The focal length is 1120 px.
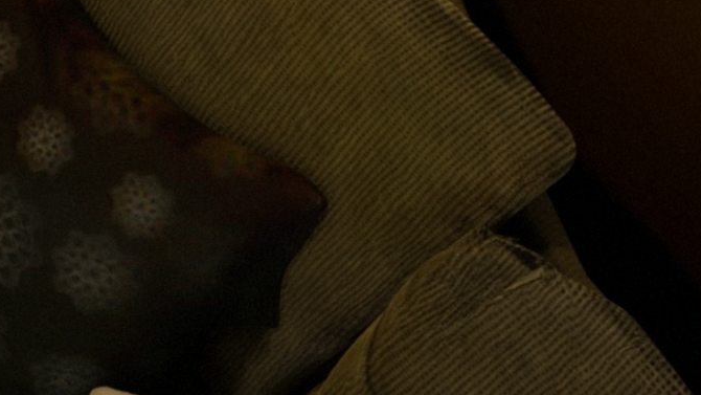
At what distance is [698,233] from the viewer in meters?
1.25

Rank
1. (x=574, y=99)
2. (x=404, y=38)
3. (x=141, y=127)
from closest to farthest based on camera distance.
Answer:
(x=404, y=38) → (x=141, y=127) → (x=574, y=99)

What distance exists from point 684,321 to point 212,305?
0.66 meters

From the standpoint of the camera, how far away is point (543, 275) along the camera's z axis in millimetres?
865

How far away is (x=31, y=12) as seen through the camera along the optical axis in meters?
0.96

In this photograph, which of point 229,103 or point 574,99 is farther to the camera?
point 574,99

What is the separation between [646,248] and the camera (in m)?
1.36

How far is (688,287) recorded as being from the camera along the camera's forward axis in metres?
1.33

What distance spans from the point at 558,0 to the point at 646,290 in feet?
1.38

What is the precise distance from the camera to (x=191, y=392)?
1.20 metres

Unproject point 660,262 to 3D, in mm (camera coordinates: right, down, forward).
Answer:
(376, 79, 1351)

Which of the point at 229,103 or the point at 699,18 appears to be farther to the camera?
the point at 699,18

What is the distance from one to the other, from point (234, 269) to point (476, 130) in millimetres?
262

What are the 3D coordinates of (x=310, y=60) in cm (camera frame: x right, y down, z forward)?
(-3.3, -11.1, 90.4)

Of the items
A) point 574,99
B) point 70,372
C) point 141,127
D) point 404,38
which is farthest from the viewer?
point 574,99

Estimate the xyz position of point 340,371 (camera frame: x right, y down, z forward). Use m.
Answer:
(-0.009, 0.152, 0.979)

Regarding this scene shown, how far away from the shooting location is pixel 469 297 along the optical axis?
0.85 meters

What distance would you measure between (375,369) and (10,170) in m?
0.35

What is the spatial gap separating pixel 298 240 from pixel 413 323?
0.557ft

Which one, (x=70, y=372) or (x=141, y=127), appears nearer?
(x=141, y=127)

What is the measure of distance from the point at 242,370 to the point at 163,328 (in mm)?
146

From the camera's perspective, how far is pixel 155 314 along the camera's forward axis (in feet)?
3.25

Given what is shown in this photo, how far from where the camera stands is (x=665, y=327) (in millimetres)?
1430
